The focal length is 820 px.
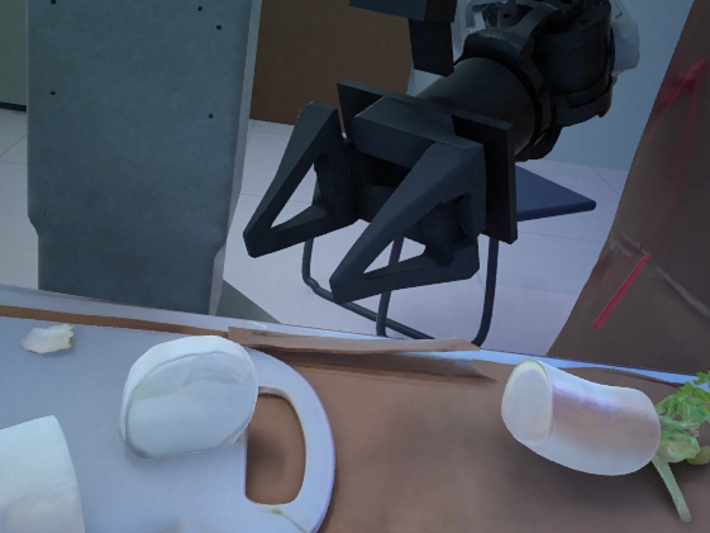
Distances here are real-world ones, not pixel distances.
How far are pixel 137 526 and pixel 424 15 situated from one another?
0.253 m

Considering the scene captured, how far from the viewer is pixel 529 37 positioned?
41.9 cm

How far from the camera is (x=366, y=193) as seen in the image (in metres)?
0.420

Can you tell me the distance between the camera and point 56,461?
0.321 metres

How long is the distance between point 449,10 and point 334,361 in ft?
0.823

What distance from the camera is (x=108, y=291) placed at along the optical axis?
0.788 m

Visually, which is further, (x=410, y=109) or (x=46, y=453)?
(x=410, y=109)

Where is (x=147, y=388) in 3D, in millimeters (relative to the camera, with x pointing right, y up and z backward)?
(-98, -58, -390)

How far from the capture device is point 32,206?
751 mm

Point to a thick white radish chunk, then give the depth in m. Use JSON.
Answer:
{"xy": [157, 408], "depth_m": 0.396}

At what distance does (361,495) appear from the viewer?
415 mm

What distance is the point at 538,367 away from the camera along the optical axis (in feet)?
1.448

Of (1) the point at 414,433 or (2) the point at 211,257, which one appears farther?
(2) the point at 211,257

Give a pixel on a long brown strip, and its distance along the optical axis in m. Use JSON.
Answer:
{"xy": [284, 341], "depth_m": 0.524}

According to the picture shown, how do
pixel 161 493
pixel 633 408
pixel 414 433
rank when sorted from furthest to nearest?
pixel 414 433
pixel 633 408
pixel 161 493

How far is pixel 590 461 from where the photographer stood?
423 millimetres

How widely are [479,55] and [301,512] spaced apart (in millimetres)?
247

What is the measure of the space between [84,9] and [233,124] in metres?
0.153

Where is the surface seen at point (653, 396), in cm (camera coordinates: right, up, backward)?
(19.7, -8.6, -54.5)
